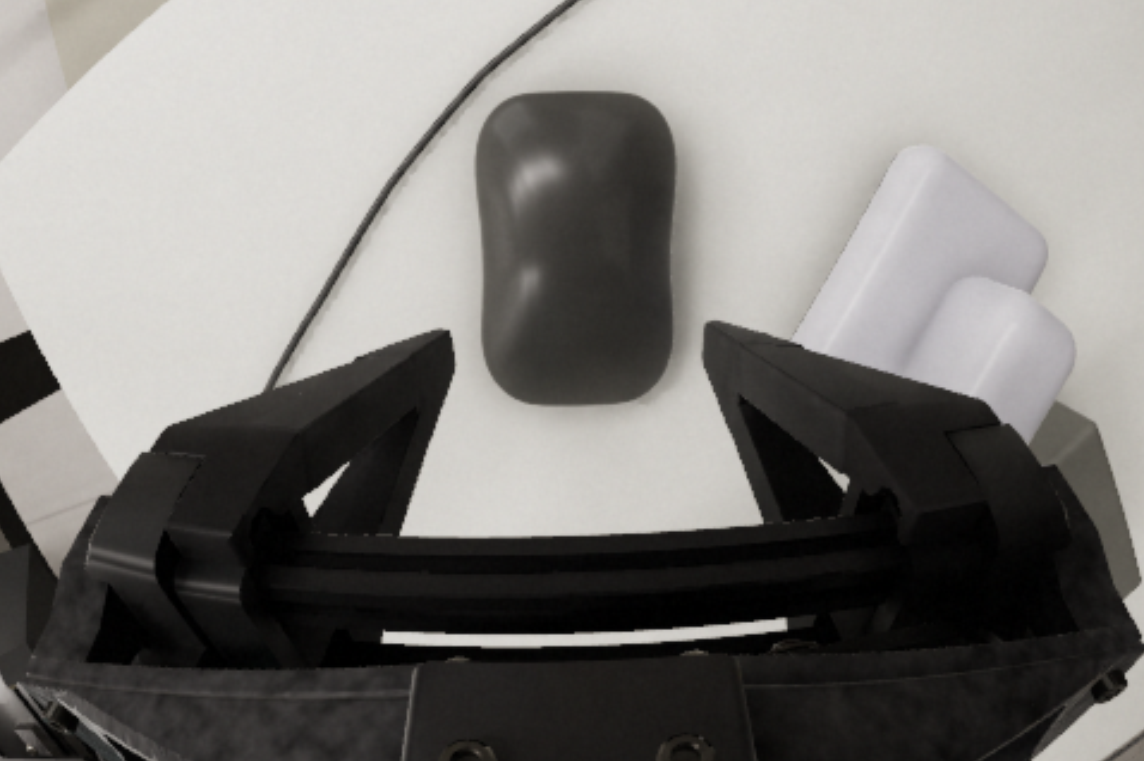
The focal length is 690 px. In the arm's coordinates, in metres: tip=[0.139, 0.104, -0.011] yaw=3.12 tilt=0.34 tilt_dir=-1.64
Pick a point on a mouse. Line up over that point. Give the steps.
Mouse: pixel (604, 197)
Where the gripper would land: (570, 303)
Error right in the image ≈ 0.011 m
Error up in the image ≈ 0.030 m
Image right, in the arm's axes = (cos(yaw), sin(yaw)) = (cos(3.12), sin(3.12)) = (-1.000, 0.022)
Image up, in the arm's axes = (-sin(yaw), cos(yaw)) = (-0.022, -1.000)
Move = error right · image right + error up · image up = 0.011 · (-1.000, 0.022) + 0.030 · (-0.022, -1.000) = (-0.012, -0.030) m
Goal = tip + move = (0.139, 0.104) + (-0.012, -0.030) = (0.127, 0.074) m
Distance to move = √((-0.012)² + (-0.030)²) = 0.032 m
Lined up before the move (within 0.02 m)? 0.032 ≥ 0.02, so no
